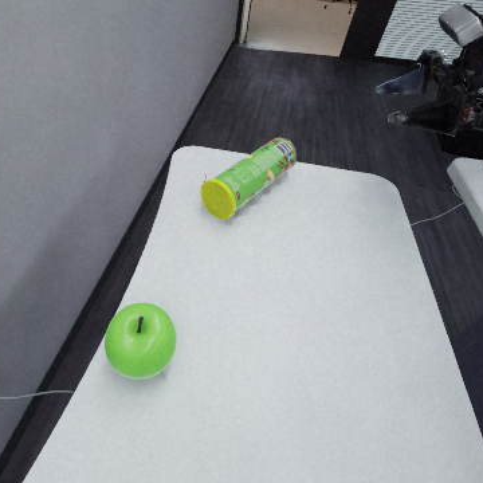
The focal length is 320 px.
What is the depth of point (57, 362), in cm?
99.0
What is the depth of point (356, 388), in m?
0.371
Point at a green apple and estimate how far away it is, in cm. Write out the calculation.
Location: (141, 340)
Edges: (140, 302), (140, 378)
Apparent span = 378 - 302 = 76 px
True span ≈ 7.8 cm
Depth = focal length · true span / apparent span = 320 · 7.8 / 76 = 32.8 cm
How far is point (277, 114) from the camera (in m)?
2.248
